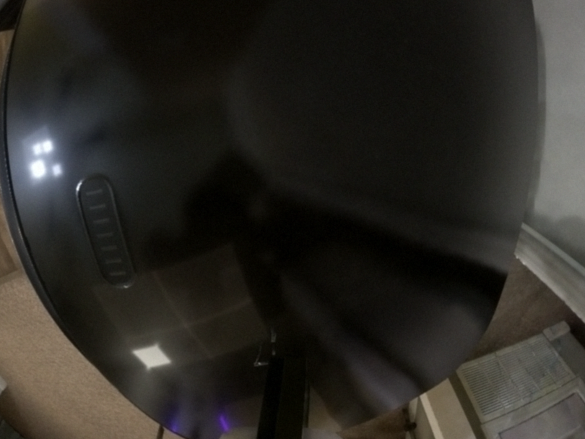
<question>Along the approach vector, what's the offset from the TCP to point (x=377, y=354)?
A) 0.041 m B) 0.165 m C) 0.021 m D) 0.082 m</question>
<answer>A)</answer>
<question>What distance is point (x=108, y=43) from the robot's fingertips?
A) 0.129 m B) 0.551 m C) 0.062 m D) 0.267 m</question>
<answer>A)</answer>
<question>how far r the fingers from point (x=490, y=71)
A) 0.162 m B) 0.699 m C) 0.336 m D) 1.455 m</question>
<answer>A)</answer>
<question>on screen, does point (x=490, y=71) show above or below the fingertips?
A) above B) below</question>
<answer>A)</answer>
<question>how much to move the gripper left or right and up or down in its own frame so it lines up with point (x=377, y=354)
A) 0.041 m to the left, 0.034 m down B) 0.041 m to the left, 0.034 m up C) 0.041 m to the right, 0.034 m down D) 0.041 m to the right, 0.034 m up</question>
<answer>C)</answer>
